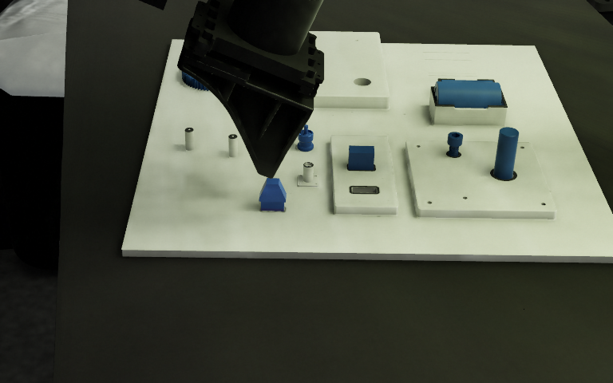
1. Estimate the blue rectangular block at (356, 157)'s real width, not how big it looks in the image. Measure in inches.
0.9in
